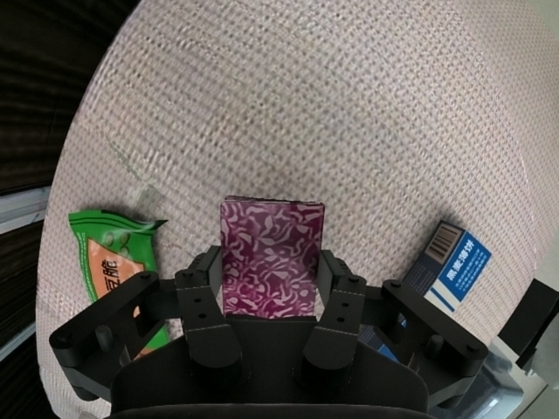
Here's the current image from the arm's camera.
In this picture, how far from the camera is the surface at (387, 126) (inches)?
8

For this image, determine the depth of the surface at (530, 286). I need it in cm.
33

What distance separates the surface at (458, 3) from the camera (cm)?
18

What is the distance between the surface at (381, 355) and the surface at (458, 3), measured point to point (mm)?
353

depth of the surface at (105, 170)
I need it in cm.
22

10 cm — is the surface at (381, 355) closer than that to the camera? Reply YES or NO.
YES

